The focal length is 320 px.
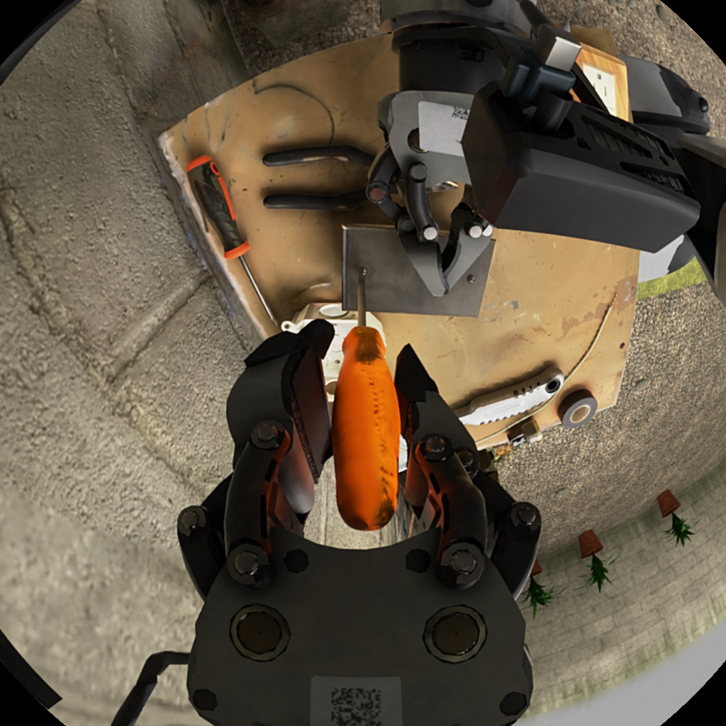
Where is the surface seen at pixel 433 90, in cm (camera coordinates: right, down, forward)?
(3.1, -12.1, 10.5)

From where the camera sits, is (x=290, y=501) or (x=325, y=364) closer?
(x=290, y=501)

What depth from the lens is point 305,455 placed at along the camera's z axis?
0.330 feet

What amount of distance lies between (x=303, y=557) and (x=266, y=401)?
42 millimetres

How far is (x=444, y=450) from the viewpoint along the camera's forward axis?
0.268ft

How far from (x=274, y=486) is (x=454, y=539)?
0.04 m

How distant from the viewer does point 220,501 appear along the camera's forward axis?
8.1cm

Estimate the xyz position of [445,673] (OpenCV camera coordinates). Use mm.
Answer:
(16, 59, 39)

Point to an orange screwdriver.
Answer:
[368, 405]

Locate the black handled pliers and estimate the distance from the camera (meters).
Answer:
(301, 154), 0.200 meters

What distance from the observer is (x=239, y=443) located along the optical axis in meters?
0.09

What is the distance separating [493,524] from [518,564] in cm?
1.6

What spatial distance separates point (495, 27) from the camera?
7.5 centimetres

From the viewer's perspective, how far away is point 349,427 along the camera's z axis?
3.55 inches

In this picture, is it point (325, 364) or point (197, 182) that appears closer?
point (197, 182)

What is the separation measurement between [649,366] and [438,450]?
201.7cm

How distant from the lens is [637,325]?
3.820 ft

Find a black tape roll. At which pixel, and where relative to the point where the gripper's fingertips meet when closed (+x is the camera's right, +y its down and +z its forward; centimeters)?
(581, 402), offset (28.2, 5.1, 21.7)

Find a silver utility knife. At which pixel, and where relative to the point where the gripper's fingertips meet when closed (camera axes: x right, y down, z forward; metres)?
[545, 388], offset (0.213, 0.030, 0.205)

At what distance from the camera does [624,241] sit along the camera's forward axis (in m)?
0.07

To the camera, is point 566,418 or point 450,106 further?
point 566,418
